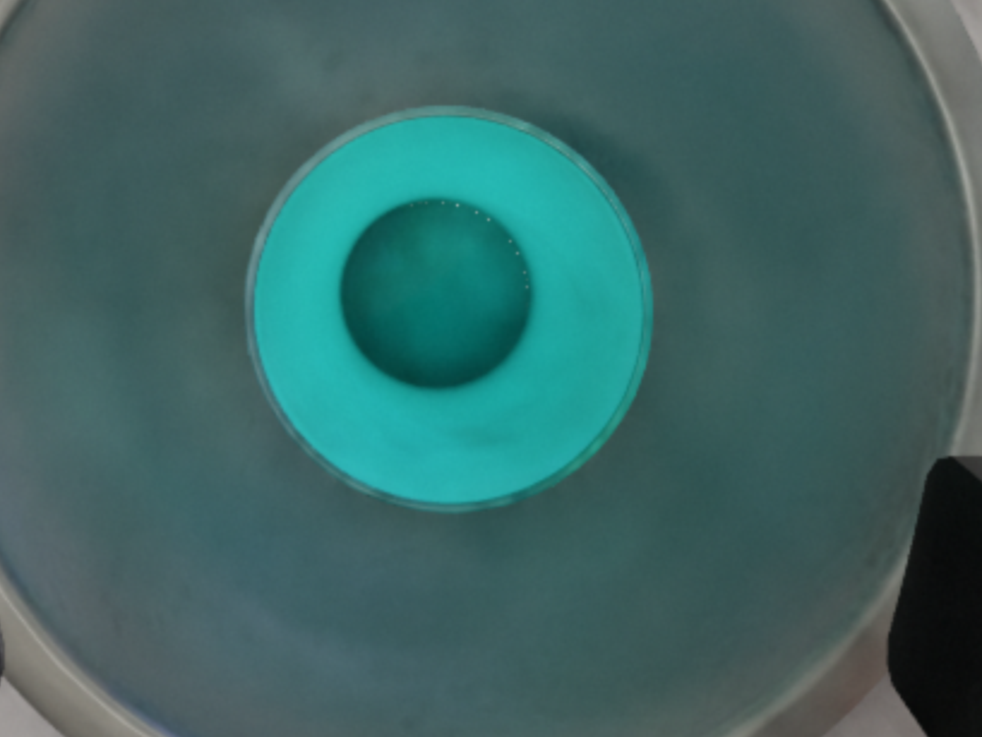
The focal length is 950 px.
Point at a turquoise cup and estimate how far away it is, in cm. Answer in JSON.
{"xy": [404, 282], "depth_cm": 17.5}
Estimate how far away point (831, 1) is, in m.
0.118
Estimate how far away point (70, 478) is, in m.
0.143
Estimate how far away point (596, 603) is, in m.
0.160
